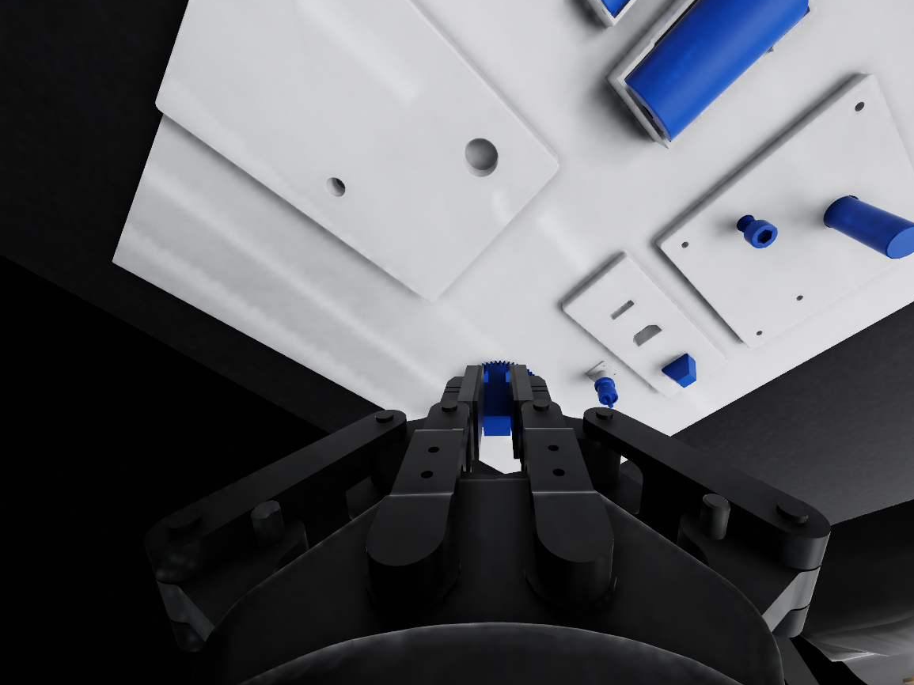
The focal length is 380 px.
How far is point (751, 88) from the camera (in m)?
0.177
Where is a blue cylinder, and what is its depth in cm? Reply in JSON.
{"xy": [889, 232], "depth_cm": 17.1}
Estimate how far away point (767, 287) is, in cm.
23.0
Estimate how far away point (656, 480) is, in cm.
9.2
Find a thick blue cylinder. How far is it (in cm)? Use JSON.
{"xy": [673, 70], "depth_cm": 14.7}
